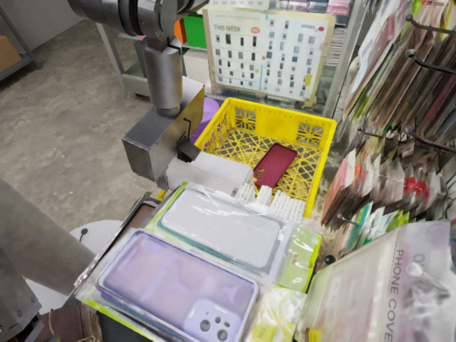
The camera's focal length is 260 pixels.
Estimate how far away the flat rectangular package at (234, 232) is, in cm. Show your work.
True size ≈ 20.1 cm
Endpoints: (166, 212), (310, 256)
Apparent size = √((310 − 166)² + (256 − 212)²) = 151 px
Distance = focal length × true size ÷ apparent size = 260 × 20.1 ÷ 151 = 34.6 cm
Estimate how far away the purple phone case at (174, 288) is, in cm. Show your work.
True size ≈ 17.6 cm
Endpoints: (110, 259), (247, 322)
Apparent size = √((247 − 110)² + (322 − 259)²) = 151 px
Distance = focal length × true size ÷ apparent size = 260 × 17.6 ÷ 151 = 30.3 cm
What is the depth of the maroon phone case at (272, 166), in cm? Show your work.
True size ≈ 7.9 cm
Endpoints: (261, 158), (283, 173)
Apparent size = √((283 − 261)² + (173 − 158)²) = 27 px
Distance = focal length × true size ÷ apparent size = 260 × 7.9 ÷ 27 = 76.1 cm
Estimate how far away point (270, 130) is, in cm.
80.5
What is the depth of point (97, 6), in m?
0.27
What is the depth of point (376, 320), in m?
0.17
